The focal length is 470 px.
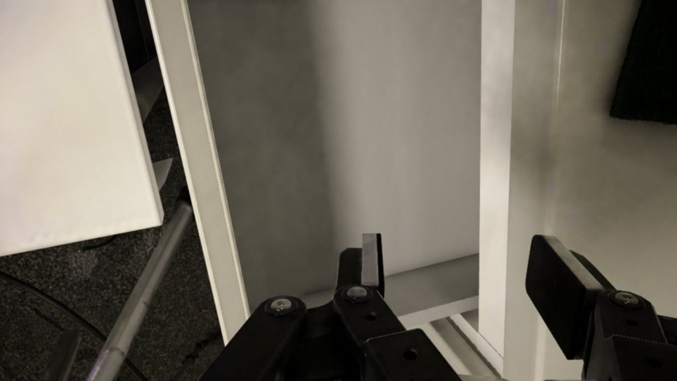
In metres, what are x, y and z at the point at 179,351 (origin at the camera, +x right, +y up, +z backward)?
(-0.414, -0.420, -1.217)

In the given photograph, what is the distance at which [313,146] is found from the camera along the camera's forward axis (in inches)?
15.66

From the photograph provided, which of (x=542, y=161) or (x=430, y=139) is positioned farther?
(x=430, y=139)

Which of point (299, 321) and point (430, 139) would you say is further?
point (430, 139)

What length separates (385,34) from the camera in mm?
385

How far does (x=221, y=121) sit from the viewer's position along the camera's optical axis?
37.0cm

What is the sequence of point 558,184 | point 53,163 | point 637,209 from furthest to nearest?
point 53,163 → point 637,209 → point 558,184

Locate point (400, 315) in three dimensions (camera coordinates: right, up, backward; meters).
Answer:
(0.053, -0.107, -0.400)

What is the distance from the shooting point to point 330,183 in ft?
1.355

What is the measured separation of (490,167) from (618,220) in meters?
0.094

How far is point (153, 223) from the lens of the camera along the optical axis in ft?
1.206

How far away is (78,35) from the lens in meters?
0.314

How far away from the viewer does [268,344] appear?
9.8 cm

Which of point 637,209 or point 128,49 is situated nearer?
point 637,209

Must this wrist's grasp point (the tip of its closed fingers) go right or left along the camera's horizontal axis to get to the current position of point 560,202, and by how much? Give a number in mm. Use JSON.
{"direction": "right", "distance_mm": 78}

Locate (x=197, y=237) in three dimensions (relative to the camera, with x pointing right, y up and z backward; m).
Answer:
(-0.343, -0.115, -1.133)

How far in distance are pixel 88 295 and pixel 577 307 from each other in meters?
1.197

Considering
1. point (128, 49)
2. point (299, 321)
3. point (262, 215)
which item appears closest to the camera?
point (299, 321)

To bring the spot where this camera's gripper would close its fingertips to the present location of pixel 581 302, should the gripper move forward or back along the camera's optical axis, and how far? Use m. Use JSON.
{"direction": "back", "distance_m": 0.041}

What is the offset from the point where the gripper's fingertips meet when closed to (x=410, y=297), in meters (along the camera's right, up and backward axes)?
(0.026, -0.075, -0.258)

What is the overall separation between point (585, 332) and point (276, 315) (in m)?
0.083

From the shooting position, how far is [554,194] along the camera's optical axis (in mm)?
242

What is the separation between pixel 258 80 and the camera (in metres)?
0.368

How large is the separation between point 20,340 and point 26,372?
0.301 feet

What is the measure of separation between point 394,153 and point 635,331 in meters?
0.327

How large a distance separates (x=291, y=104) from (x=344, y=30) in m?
0.073

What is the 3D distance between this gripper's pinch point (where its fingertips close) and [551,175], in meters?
0.107
